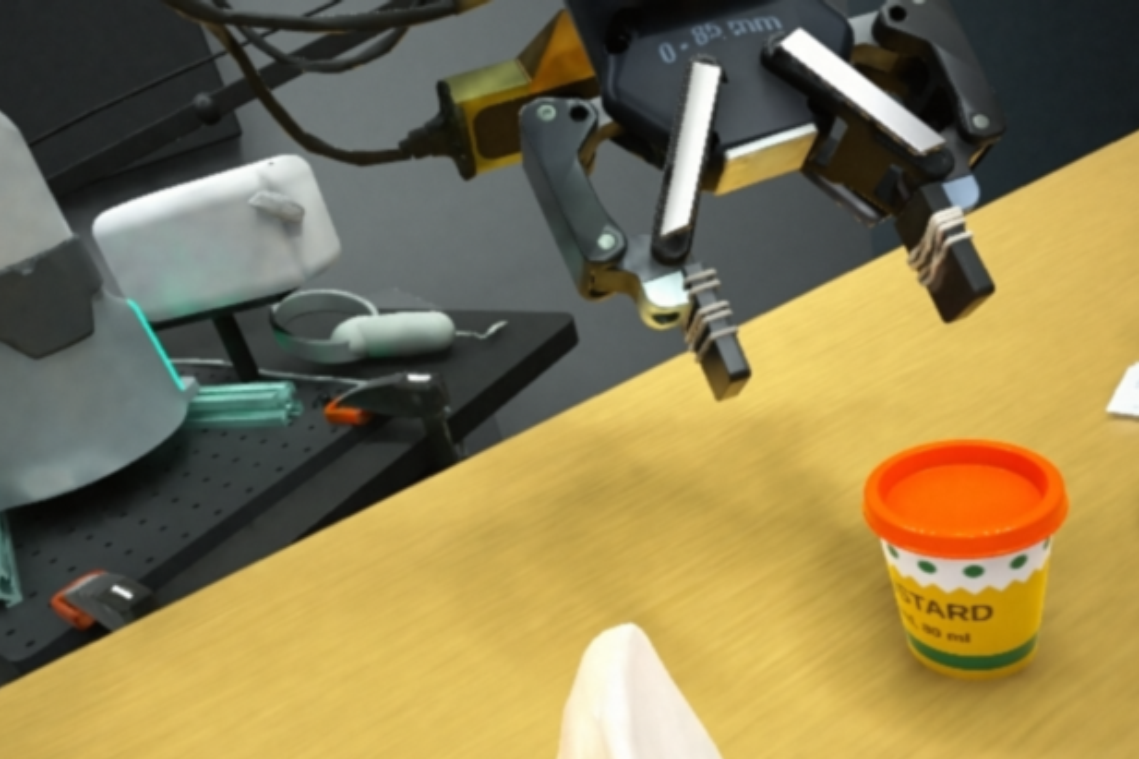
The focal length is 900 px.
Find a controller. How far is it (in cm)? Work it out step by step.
Pixel: (399, 342)
Endpoints: (271, 326), (503, 326)
Apparent size = 503 - 271 = 232 px
Actual size ≈ 19.8 cm
Distance from the camera = focal length · actual size / apparent size = 900 · 19.8 / 232 = 76.8 cm
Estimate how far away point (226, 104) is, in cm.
87.4
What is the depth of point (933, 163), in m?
0.268
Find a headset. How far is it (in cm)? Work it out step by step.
Pixel: (176, 250)
Endpoints: (112, 273), (326, 210)
Apparent size = √((326 - 112)² + (273 - 210)²) = 223 px
Actual size ≈ 17.5 cm
Distance from the camera = focal length · actual size / apparent size = 900 · 17.5 / 223 = 70.6 cm
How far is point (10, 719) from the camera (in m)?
0.379
